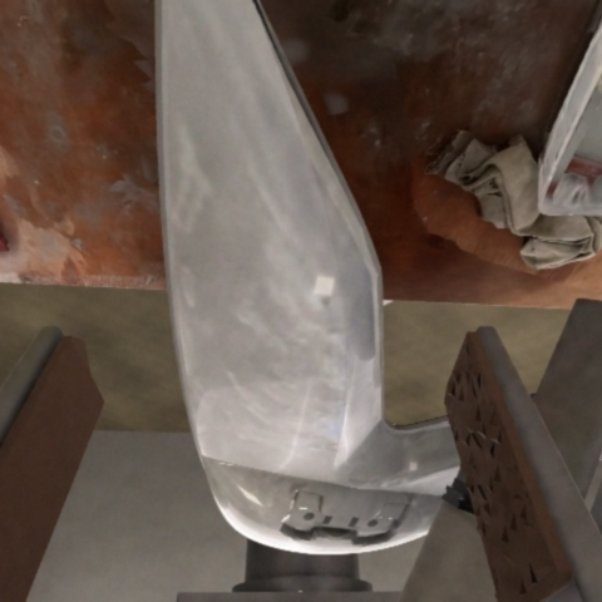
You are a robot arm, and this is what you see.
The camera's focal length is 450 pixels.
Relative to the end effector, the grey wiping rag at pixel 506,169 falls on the right.
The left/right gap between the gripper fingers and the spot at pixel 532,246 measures 24 cm right.
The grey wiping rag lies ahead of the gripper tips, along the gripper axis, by 31 cm.
